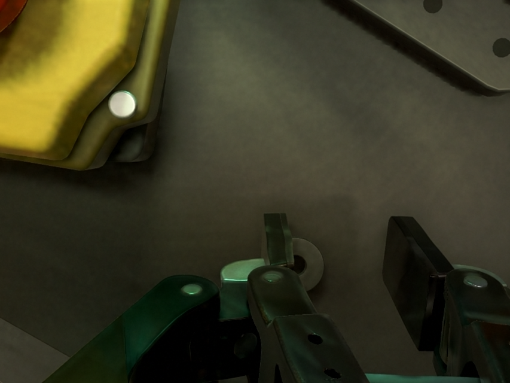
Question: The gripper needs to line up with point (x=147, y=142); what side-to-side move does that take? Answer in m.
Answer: Best guess: 0.058 m left.

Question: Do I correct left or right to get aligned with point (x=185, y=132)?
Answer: Left, as far as I can tell.

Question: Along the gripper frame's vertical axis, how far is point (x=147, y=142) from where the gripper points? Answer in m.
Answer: Shift 0.030 m up.

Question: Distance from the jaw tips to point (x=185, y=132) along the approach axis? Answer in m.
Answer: About 0.027 m along the axis.

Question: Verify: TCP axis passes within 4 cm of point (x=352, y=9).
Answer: no

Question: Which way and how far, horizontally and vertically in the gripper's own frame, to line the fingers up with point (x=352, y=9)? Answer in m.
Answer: It's 0.006 m right and 0.068 m up in the gripper's frame.

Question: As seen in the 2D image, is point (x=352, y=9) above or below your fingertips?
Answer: In the 2D image, point (x=352, y=9) is above the fingertips.

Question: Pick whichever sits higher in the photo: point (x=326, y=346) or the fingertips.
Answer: In the photo, the fingertips appear higher than point (x=326, y=346).

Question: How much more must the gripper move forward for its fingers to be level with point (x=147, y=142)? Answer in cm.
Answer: About 0.7 cm.

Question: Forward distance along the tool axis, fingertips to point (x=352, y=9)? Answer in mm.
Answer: 34 mm from the fingertips.

